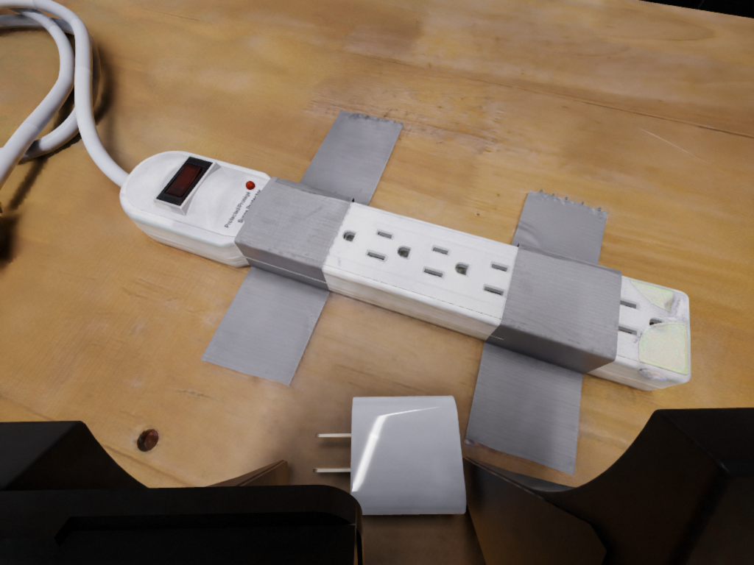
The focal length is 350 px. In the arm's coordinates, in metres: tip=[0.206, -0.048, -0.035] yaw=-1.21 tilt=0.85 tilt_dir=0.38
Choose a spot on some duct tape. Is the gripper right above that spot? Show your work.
Duct tape: at (294, 218)
Going straight down, the gripper lands at: (375, 466)
Offset right in the picture ≈ -0.039 m
Offset up in the picture ≈ 0.112 m
Picture right, in the arm's axes = (cos(yaw), sin(yaw)) = (cos(-1.21), sin(-1.21)) = (0.353, -0.936)
Picture up, in the arm's axes = (-sin(yaw), cos(yaw)) = (0.936, 0.353)
Move = offset right × picture right + offset up × picture up = -0.039 × (0.353, -0.936) + 0.112 × (0.936, 0.353) = (0.091, 0.076) m
Goal = tip + move = (0.206, -0.048) + (0.091, 0.076) = (0.297, 0.028) m
Distance to move = √(0.091² + 0.076²) = 0.119 m
Lined up (within 0.02 m)? 0.119 ≥ 0.02, so no
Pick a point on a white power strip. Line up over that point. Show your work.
White power strip: at (428, 272)
Going straight down, the gripper lands at: (375, 466)
Offset right in the picture ≈ 0.027 m
Offset up in the picture ≈ 0.083 m
Picture right, in the arm's axes = (cos(yaw), sin(yaw)) = (cos(-1.21), sin(-1.21)) = (0.353, -0.936)
Picture up, in the arm's axes = (-sin(yaw), cos(yaw)) = (0.936, 0.353)
Move = offset right × picture right + offset up × picture up = 0.027 × (0.353, -0.936) + 0.083 × (0.936, 0.353) = (0.087, 0.004) m
Goal = tip + move = (0.206, -0.048) + (0.087, 0.004) = (0.293, -0.044) m
Distance to move = √(0.087² + 0.004²) = 0.087 m
Lined up before moving (within 0.02 m)? 0.087 ≥ 0.02, so no
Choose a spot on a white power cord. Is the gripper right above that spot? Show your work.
White power cord: at (26, 148)
Going straight down, the gripper lands at: (375, 466)
Offset right in the picture ≈ -0.219 m
Offset up in the picture ≈ 0.183 m
Picture right, in the arm's axes = (cos(yaw), sin(yaw)) = (cos(-1.21), sin(-1.21)) = (0.353, -0.936)
Picture up, in the arm's axes = (-sin(yaw), cos(yaw)) = (0.936, 0.353)
Move = offset right × picture right + offset up × picture up = -0.219 × (0.353, -0.936) + 0.183 × (0.936, 0.353) = (0.094, 0.270) m
Goal = tip + move = (0.206, -0.048) + (0.094, 0.270) = (0.300, 0.222) m
Distance to move = √(0.094² + 0.270²) = 0.286 m
Lined up (within 0.02 m)? 0.286 ≥ 0.02, so no
